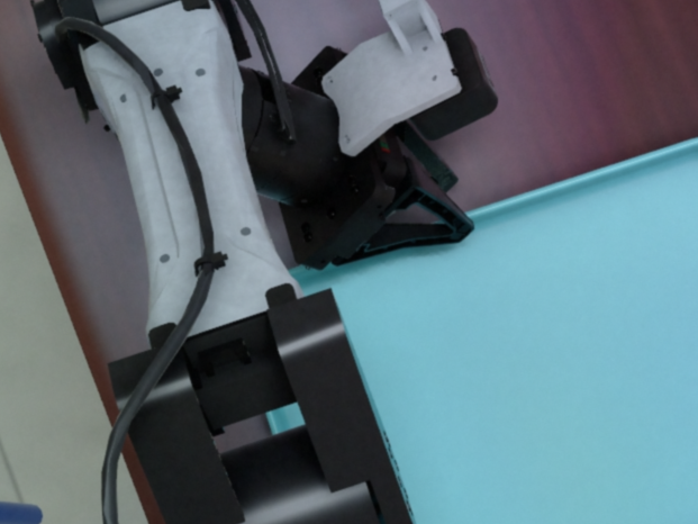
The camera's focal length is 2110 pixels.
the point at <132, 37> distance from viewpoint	35.8 inches
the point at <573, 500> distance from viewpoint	45.0 inches
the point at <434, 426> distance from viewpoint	45.2 inches
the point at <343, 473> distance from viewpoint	32.0 inches
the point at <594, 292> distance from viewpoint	45.3 inches
